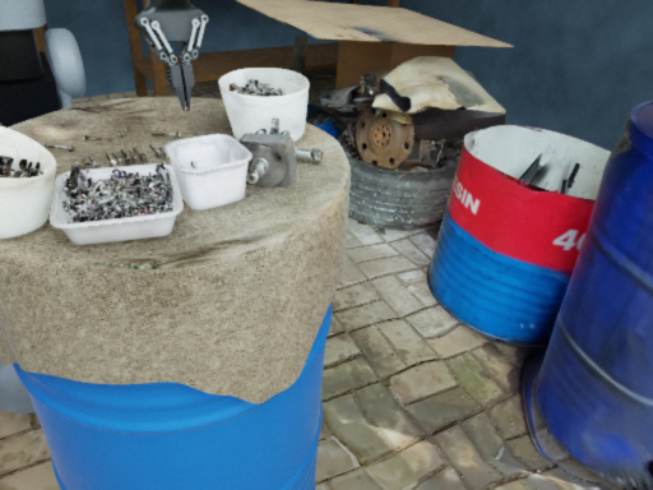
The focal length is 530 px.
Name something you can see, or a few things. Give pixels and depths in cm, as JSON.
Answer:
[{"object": "small white box", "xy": [213, 190], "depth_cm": 71.1}, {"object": "large white rectangular box", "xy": [129, 232], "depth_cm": 62.7}, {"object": "steel valve block", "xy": [273, 163], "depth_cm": 76.1}]

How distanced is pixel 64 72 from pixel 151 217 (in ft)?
2.164

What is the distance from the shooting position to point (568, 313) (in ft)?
4.598

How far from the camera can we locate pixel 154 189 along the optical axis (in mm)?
697

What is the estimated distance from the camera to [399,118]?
2.190 metres

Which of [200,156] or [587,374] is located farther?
[587,374]

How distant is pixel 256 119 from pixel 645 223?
0.821 m

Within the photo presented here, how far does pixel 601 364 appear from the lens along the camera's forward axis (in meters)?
1.282

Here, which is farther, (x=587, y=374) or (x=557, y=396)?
(x=557, y=396)

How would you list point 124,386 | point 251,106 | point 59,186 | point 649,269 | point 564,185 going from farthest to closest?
point 564,185 > point 649,269 > point 251,106 > point 124,386 > point 59,186

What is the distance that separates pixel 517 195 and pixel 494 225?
0.125 metres

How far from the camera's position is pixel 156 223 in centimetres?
63.0

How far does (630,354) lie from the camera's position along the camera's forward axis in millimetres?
1206

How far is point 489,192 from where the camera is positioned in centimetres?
163.1

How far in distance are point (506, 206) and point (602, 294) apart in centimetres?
43.9

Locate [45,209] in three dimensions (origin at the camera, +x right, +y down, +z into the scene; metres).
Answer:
(-0.342, -0.043, 0.642)

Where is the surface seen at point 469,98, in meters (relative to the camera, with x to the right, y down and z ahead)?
(0.562, -0.572, 2.067)

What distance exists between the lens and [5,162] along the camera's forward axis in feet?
2.289
